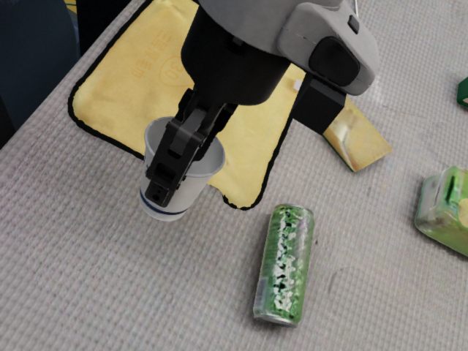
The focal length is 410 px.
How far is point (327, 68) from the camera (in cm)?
25.3
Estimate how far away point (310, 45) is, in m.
0.245
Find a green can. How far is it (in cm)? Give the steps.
Pixel: (289, 256)
Edges: (275, 325), (297, 204)
Apparent span = sqrt((297 - 275)**2 + (325 - 204)**2) = 123 px
Actual span ~ 14.7 cm
Distance from the camera = focal length * actual span / apparent span = 410 * 14.7 / 123 = 49.0 cm
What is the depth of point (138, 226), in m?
0.500
